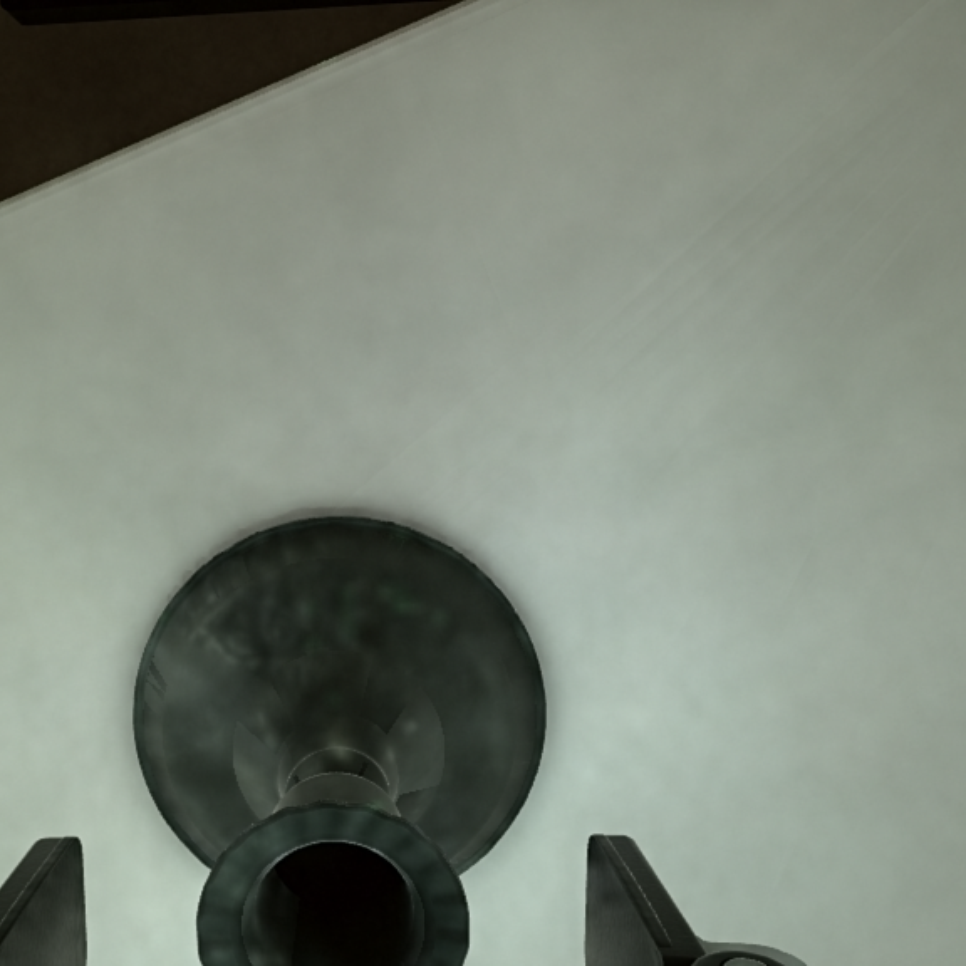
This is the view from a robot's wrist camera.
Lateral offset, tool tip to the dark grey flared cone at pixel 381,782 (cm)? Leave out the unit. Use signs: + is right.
0.8
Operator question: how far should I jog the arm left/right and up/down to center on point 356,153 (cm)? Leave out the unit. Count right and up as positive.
[0.3, 12.7]
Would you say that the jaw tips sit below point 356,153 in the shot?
yes
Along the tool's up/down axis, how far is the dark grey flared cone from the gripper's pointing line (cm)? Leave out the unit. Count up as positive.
0.3
